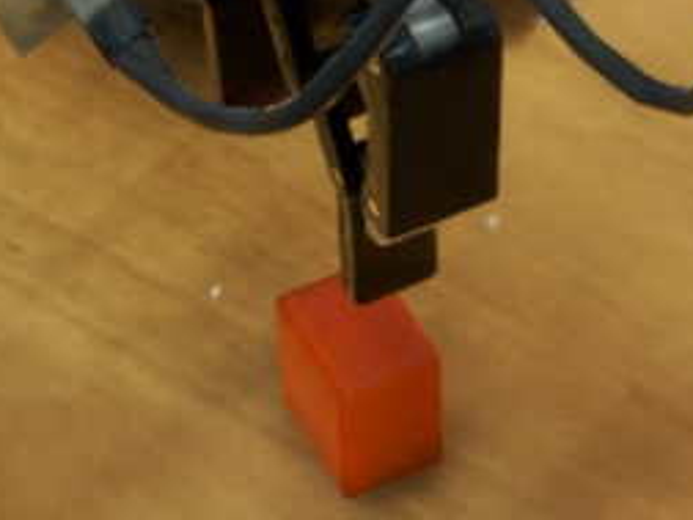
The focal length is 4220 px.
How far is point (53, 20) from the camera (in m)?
0.805
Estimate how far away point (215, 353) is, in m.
1.052
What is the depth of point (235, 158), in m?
1.102
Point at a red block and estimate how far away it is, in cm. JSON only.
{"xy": [356, 353], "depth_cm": 99.7}
